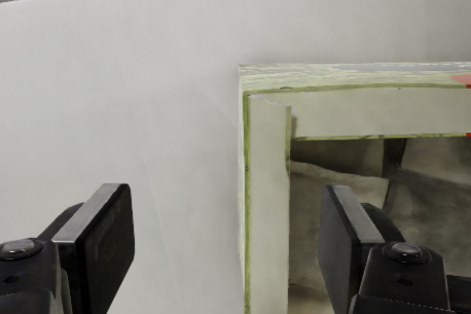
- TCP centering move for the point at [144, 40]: Left: 57 millimetres; up: 42 millimetres.
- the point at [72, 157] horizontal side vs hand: Left.
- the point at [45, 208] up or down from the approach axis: Down.
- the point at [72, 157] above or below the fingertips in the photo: Above.
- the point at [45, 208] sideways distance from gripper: Left: 133 millimetres.
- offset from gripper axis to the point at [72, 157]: Left: 110 millimetres; down: 33 millimetres.
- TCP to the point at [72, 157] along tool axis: 189 millimetres.
